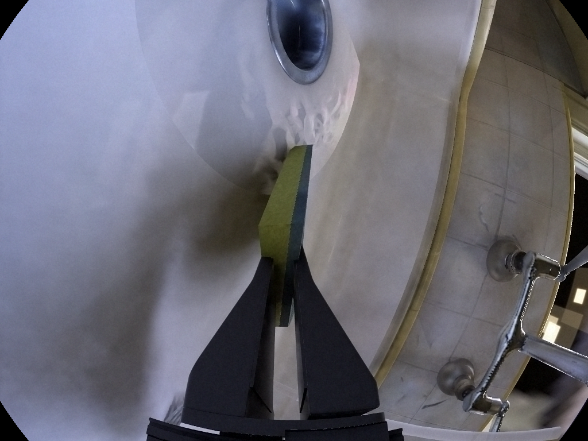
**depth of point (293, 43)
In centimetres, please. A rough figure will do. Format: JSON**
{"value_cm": 19}

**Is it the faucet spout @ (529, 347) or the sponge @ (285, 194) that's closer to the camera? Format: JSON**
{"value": "sponge"}

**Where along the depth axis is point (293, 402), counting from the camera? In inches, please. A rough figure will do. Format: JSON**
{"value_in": 12}

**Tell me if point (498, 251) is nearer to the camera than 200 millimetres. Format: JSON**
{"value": false}

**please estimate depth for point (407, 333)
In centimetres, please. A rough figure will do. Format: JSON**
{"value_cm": 31}

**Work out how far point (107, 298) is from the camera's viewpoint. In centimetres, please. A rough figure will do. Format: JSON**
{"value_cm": 8}

